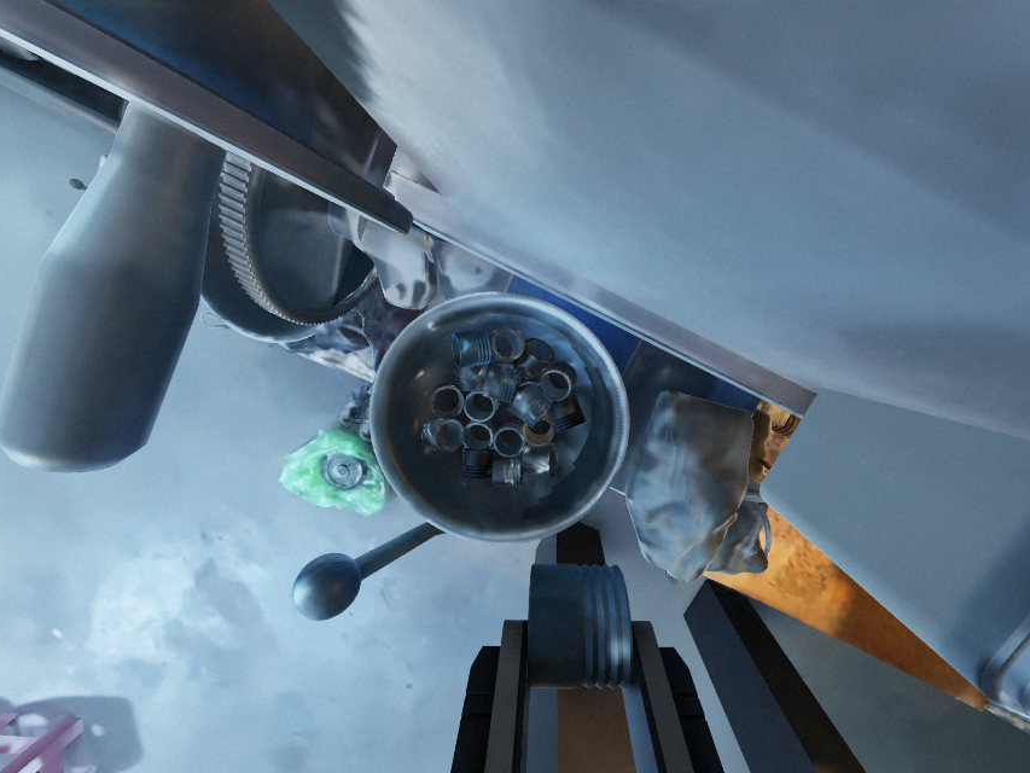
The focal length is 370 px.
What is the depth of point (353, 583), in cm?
25.9
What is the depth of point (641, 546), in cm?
31.3
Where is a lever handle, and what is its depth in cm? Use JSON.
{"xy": [318, 593], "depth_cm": 24.4}
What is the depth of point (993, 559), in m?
0.117
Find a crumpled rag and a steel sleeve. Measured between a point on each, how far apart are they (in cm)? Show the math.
Crumpled rag: pixel (699, 464), depth ≈ 27.6 cm
Steel sleeve: pixel (598, 647), depth ≈ 8.8 cm
Difference across the image ≈ 10.1 cm
Depth difference = 27.6 - 8.8 = 18.8 cm
Straight-line distance = sqrt(difference across the image^2 + depth difference^2) = sqrt(10.1^2 + 18.8^2) = 21.3 cm
